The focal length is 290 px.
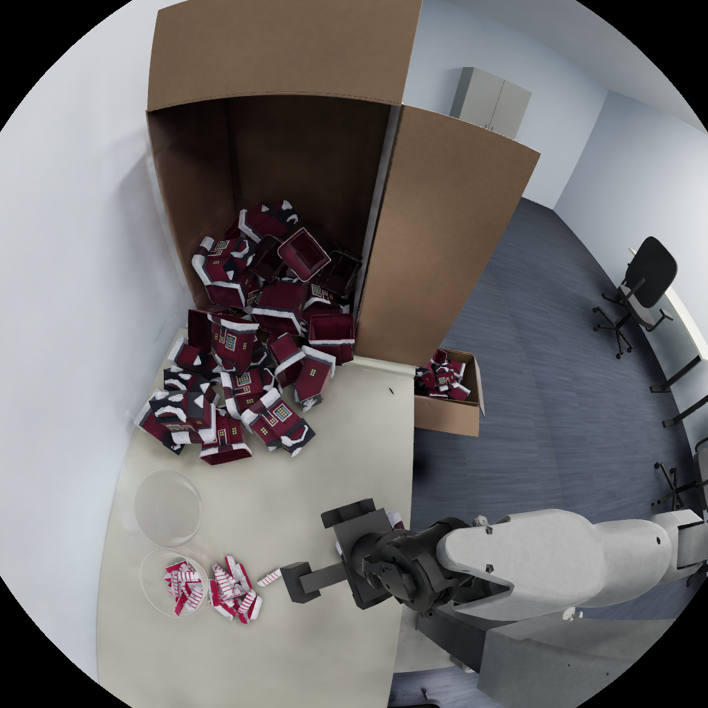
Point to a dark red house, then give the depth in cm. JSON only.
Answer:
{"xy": [285, 428], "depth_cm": 50.7}

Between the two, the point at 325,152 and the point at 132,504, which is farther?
the point at 325,152

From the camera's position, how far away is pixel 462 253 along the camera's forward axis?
1.335 ft

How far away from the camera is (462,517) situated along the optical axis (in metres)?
1.127

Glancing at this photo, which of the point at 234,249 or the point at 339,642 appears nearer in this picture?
the point at 339,642

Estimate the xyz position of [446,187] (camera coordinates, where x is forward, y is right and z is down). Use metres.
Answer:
(0.325, 0.124, -0.221)

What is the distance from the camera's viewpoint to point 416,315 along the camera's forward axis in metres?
0.534

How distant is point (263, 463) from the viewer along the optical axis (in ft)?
1.678

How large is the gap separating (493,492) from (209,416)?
4.392 feet

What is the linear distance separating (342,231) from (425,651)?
1379mm

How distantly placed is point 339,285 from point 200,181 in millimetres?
390

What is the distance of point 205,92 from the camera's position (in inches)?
8.72

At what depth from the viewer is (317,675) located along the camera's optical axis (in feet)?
0.914

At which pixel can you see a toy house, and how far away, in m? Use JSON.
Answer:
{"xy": [321, 375], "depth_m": 0.546}

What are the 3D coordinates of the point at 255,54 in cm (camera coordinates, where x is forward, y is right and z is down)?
(19.4, -11.7, -35.6)

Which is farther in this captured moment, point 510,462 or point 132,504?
point 510,462

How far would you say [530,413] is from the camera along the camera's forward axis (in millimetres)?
1497

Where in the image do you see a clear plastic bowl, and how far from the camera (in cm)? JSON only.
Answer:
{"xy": [159, 515], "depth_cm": 40.7}

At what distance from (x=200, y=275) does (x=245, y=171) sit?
0.279 meters

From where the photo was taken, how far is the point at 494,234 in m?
0.368
